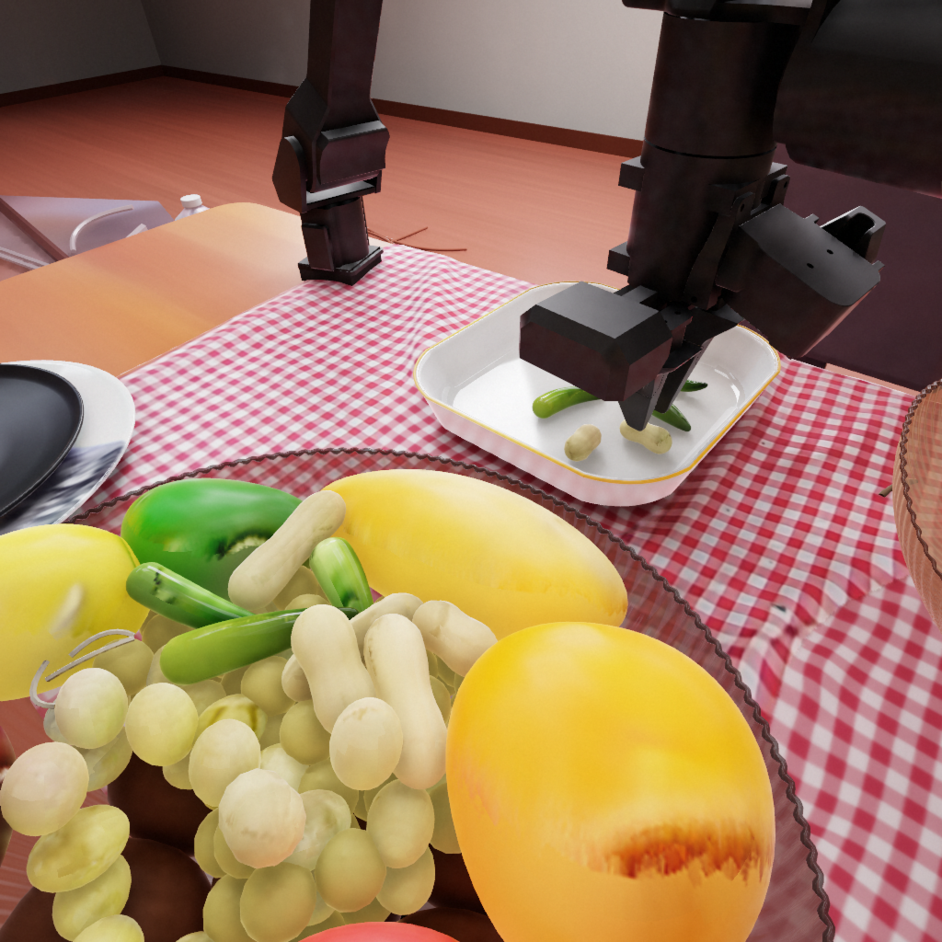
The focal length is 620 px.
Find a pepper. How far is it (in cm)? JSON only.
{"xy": [355, 590], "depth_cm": 19.1}
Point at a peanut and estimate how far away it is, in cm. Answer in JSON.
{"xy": [259, 581], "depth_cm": 18.9}
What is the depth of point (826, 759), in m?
0.26
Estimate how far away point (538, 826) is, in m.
0.11
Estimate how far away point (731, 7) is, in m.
0.23
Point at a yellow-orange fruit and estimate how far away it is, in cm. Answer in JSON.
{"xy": [581, 821], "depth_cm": 11.1}
